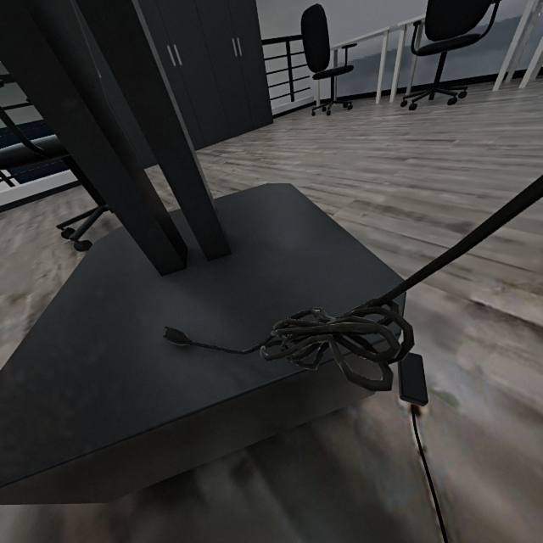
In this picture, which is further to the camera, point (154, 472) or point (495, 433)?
point (495, 433)

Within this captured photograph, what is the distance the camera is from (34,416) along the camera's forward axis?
0.806 feet

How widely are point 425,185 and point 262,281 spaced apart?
1.089 meters

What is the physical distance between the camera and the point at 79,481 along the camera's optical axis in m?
0.246

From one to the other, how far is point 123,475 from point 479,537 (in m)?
0.481

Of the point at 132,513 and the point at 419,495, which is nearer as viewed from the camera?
the point at 419,495

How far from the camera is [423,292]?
563 millimetres

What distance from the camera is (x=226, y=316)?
0.993ft

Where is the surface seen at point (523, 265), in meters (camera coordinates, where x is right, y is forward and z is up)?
(0.692, 0.567, 0.015)

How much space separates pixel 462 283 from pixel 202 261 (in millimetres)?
678

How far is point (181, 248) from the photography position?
42.7 centimetres

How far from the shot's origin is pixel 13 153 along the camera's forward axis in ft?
2.861

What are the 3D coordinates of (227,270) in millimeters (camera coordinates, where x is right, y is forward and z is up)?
(-81, 383, 2)

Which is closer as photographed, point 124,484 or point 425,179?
point 124,484

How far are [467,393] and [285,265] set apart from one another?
42.0cm

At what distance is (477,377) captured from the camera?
0.401 m

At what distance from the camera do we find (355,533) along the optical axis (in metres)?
0.294
